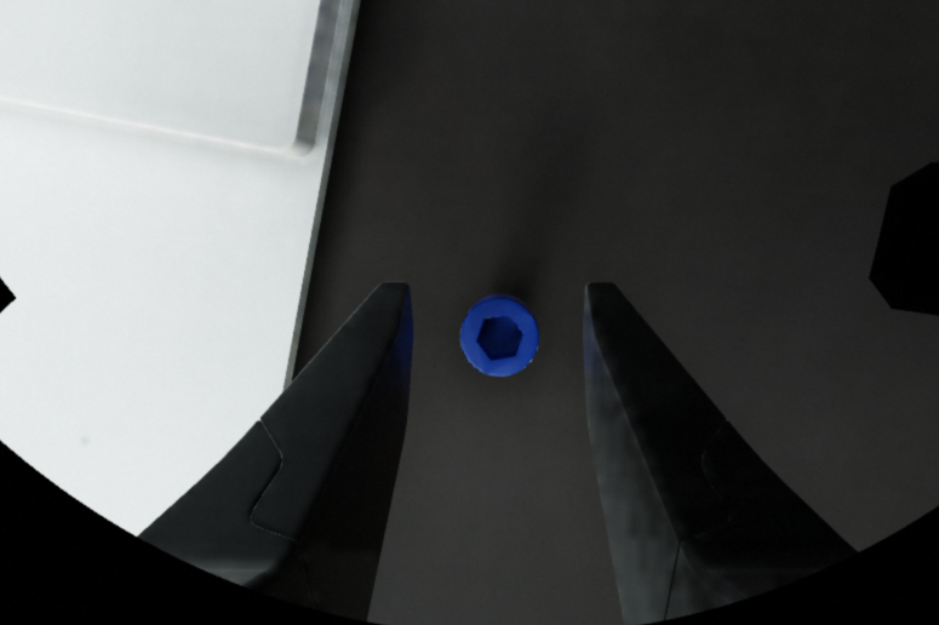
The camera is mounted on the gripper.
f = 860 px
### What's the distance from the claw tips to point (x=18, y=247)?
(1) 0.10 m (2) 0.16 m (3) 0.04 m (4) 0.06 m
1

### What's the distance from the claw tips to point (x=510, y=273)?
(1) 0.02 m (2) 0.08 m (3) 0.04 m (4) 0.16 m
3

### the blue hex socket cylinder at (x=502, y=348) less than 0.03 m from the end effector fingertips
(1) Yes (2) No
1

